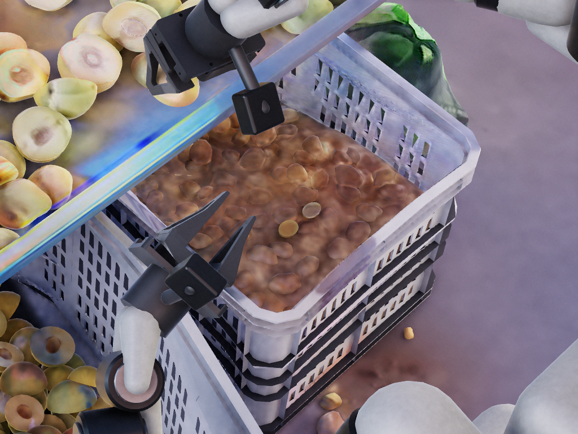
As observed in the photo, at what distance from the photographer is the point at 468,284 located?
7.295ft

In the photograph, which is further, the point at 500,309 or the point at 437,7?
the point at 437,7

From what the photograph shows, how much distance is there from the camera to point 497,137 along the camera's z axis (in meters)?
2.367

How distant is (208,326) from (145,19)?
1.239 ft

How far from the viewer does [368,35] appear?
2163 mm

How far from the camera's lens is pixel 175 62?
5.510 feet

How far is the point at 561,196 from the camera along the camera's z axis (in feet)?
7.610

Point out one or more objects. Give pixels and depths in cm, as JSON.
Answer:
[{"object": "light grey plastic basket", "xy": [259, 352], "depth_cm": 192.2}]

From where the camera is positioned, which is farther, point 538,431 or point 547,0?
point 547,0

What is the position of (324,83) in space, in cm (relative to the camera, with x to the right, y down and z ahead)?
(4.3, -16.4, 213.8)

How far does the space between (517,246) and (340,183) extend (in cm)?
29.7

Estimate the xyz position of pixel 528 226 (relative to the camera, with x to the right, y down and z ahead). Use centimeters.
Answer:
(31.5, 1.3, 228.5)

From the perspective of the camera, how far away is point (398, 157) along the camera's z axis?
2.114m

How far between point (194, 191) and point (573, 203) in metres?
0.533

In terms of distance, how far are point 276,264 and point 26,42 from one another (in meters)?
0.398

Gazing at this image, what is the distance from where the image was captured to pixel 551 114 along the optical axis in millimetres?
2400

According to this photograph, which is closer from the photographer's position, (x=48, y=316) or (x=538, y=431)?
(x=538, y=431)

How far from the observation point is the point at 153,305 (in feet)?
5.351
